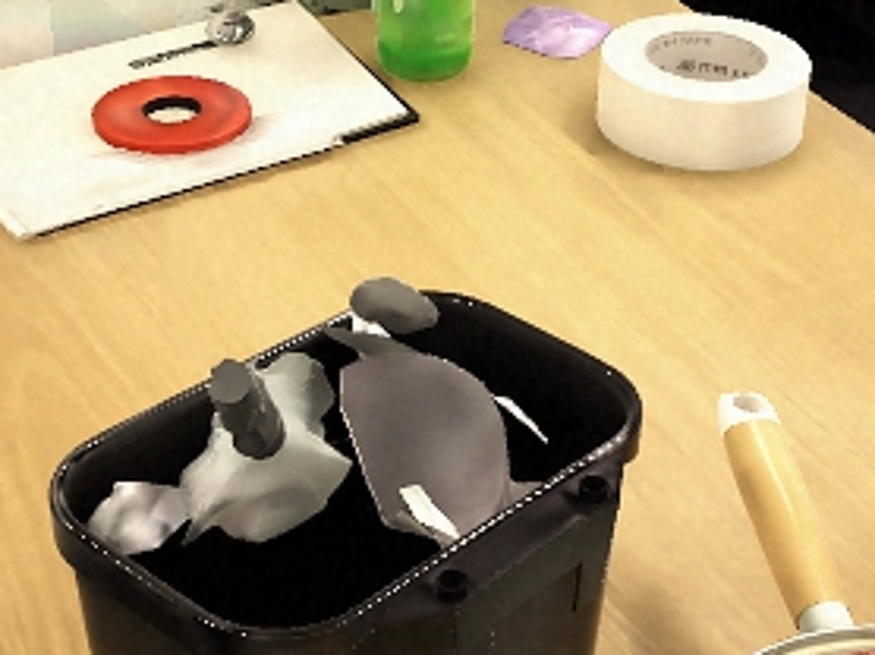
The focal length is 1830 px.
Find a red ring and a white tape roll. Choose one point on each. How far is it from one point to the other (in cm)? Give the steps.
Red ring: at (196, 133), depth ≈ 111.8 cm
White tape roll: at (681, 83), depth ≈ 113.4 cm
Offset across the image ≈ 29.9 cm
Depth offset = 113.4 - 111.8 = 1.6 cm
Total distance = √(offset across the image² + depth offset²) = √(29.9² + 1.6²) = 29.9 cm
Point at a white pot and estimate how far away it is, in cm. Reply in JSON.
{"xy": [775, 499], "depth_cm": 72.7}
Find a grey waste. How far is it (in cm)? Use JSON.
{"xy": [395, 404], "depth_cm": 62.3}
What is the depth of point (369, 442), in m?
0.616
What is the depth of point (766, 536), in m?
0.719
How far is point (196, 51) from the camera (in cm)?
123.5
